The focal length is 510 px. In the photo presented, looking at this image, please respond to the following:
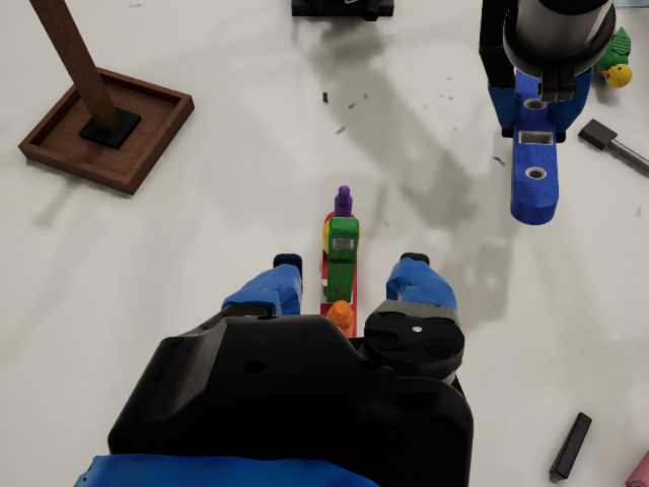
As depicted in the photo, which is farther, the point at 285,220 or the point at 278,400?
the point at 285,220

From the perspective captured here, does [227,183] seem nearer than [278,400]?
No

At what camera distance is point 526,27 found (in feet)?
0.69

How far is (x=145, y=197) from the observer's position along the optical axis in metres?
0.40

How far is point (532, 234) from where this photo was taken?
0.39 meters

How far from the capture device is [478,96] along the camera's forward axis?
45.6 cm

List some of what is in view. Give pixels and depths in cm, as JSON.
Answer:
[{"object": "perch", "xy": [85, 137], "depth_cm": 41.8}, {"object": "wedge", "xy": [573, 437], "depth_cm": 30.6}, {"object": "pin", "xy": [596, 138], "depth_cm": 42.2}, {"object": "purple peg", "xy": [346, 209], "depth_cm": 31.4}, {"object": "green bar", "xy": [348, 237], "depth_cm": 27.3}]

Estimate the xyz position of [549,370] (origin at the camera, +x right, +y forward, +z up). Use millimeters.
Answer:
(146, 334, -83)

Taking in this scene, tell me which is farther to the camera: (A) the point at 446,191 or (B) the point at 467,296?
(A) the point at 446,191

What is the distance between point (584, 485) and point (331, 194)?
254mm

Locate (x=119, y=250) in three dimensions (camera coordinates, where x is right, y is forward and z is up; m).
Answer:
(-0.150, 0.376, -0.005)

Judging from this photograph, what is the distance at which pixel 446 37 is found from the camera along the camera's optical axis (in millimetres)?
496

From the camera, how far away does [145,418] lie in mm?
92

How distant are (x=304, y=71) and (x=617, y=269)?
0.31 metres

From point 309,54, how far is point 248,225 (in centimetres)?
19.4

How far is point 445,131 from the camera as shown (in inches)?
17.16

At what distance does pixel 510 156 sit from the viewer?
423 mm

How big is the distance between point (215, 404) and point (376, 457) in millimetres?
30
